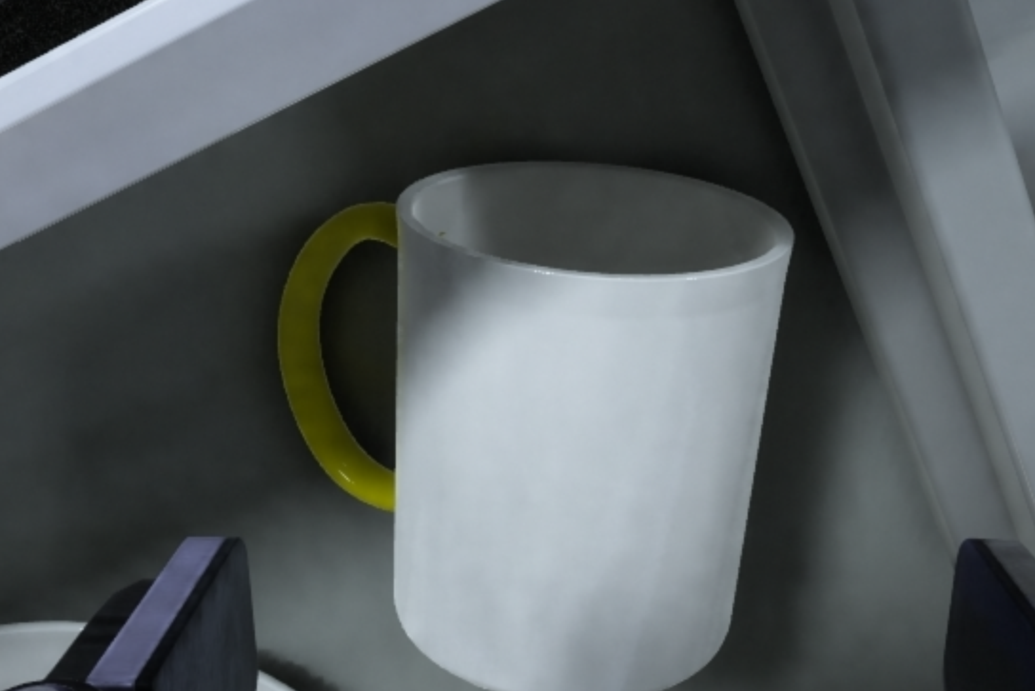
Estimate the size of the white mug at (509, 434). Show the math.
Real span ≈ 12.1 cm
Opposite edges: (469, 681), (555, 162)
Span in pixels = sqrt((555 - 469)^2 + (681 - 162)^2) = 526 px
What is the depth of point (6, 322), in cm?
31.9
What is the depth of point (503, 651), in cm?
26.7
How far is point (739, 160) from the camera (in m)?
0.299
